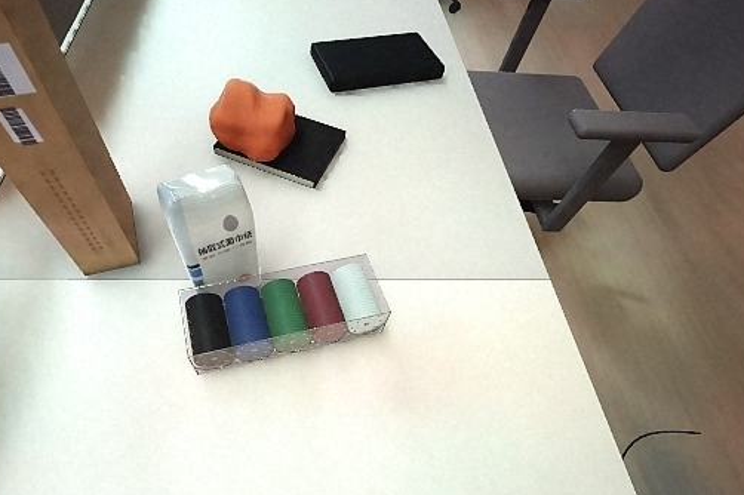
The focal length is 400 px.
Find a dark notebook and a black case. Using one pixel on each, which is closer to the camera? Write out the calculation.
Dark notebook: pixel (311, 165), depth ≈ 55.4 cm
Black case: pixel (405, 49), depth ≈ 70.4 cm
Compare the depths: 55.4 < 70.4
Answer: dark notebook
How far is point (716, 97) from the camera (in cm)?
85.3
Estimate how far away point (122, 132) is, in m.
0.586
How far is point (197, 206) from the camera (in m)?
0.333
